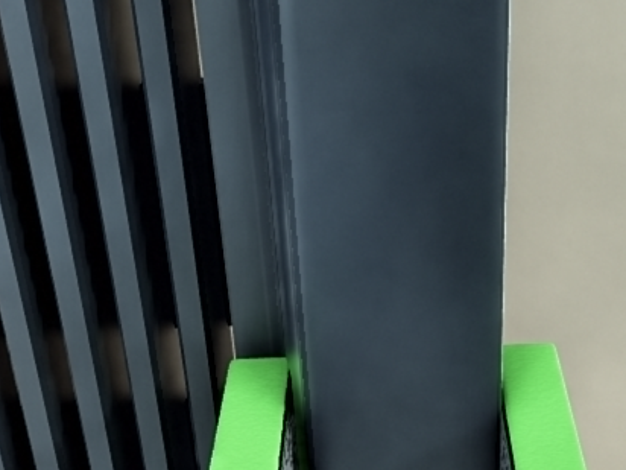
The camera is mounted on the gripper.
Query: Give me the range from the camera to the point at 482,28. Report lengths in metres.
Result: 0.122 metres
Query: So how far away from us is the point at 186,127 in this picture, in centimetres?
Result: 15.0 centimetres
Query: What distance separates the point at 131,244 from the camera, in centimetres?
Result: 15.7 centimetres
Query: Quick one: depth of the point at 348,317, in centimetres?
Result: 13.9 centimetres
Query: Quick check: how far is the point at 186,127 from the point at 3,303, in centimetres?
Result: 3.7 centimetres
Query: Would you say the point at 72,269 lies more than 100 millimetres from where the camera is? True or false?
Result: true
